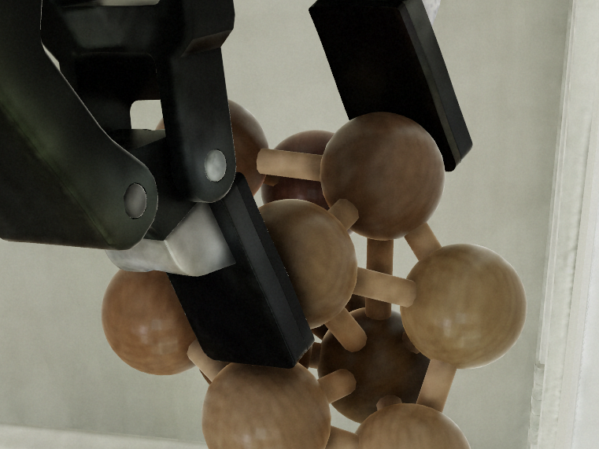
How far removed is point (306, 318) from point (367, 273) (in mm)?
18

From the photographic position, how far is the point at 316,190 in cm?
37.9

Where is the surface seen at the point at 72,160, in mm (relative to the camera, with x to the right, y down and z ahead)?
(-34, -9, 278)

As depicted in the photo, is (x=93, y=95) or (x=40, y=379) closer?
(x=93, y=95)

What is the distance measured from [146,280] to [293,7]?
0.78 meters

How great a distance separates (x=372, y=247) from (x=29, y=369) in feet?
3.42

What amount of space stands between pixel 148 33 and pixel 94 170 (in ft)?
0.09

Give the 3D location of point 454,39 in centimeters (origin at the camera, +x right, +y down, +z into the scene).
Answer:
(9.2, -10.9, 111.8)

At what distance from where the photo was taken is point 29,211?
29.0cm

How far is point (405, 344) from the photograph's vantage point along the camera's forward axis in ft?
1.20

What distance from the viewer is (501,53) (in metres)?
1.12

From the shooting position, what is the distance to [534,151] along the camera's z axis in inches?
46.00

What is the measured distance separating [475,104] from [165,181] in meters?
0.86

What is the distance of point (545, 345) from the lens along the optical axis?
47.99 inches

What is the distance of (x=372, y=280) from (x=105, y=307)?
5.2cm

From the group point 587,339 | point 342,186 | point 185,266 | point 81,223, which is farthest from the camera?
point 587,339

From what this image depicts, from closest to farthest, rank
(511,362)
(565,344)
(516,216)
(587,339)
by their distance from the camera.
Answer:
(587,339) < (565,344) < (516,216) < (511,362)

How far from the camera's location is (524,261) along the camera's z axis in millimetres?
1234

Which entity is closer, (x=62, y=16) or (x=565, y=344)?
(x=62, y=16)

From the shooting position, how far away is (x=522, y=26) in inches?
43.48

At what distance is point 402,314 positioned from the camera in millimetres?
354

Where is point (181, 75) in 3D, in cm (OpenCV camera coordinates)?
(-1.9, -2.3, 29.6)

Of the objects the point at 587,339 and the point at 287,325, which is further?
the point at 587,339
